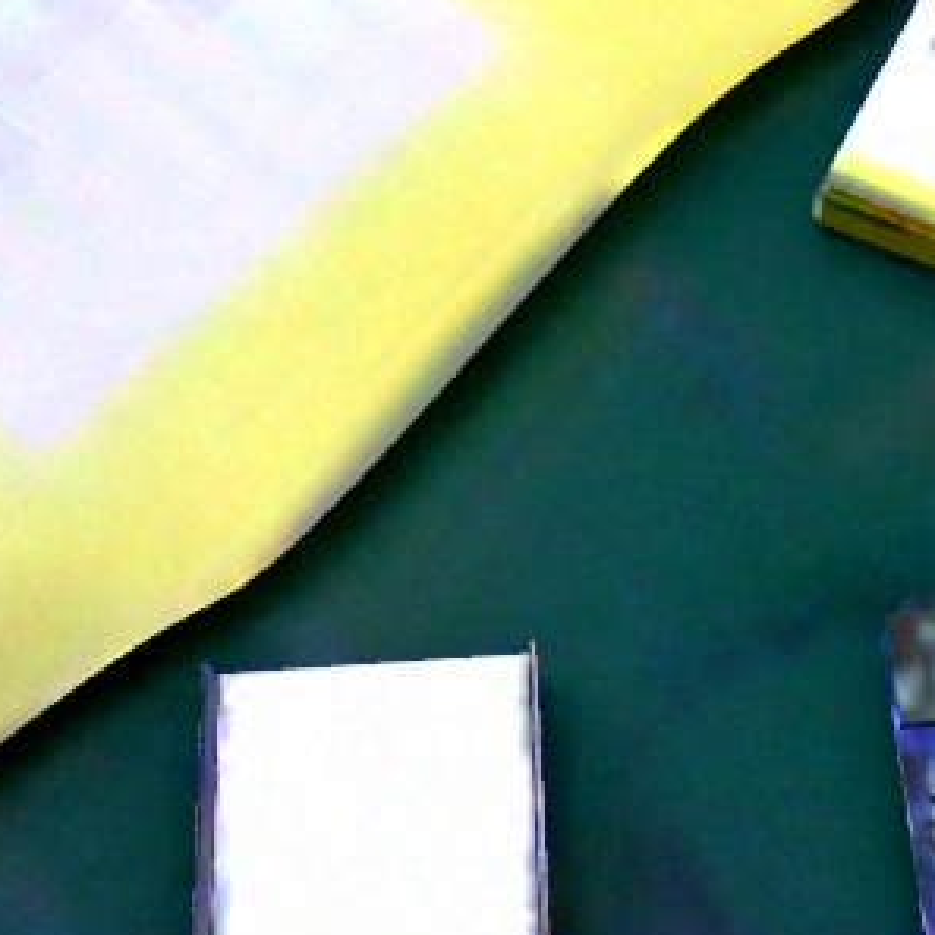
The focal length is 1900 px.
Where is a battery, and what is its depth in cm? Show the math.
Location: (347, 788)
Opposite edges: (195, 873), (544, 857)
Size in pixels = √((544 - 195)² + (873 - 857)²) = 349 px
Real size ≈ 2.7 cm
Distance from the camera = focal length × real size / size in pixels = 1900 × 2.7 / 349 = 14.7 cm
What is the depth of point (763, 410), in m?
0.172
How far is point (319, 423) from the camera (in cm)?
16.6
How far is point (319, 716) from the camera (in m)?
0.154
